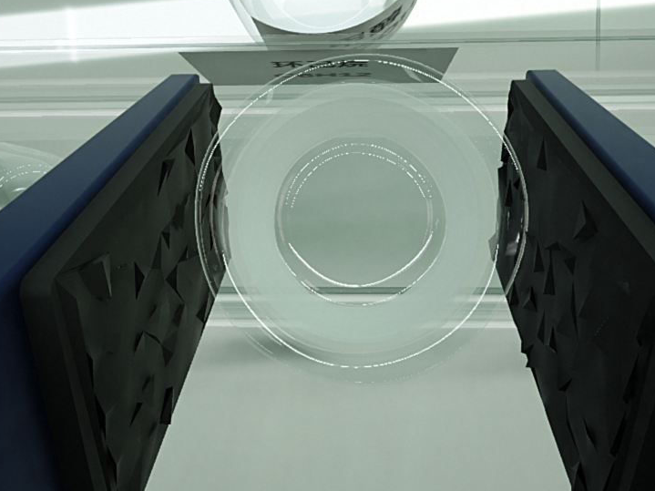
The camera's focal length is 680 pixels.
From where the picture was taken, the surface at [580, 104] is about seven centimetres away.
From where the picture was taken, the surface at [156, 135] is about seven centimetres away.
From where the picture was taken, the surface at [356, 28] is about twelve centimetres away.
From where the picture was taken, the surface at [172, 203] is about seven centimetres away.
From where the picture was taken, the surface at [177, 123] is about seven centimetres away.
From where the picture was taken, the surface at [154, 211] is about six centimetres away.
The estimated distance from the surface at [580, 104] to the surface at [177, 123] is four centimetres.
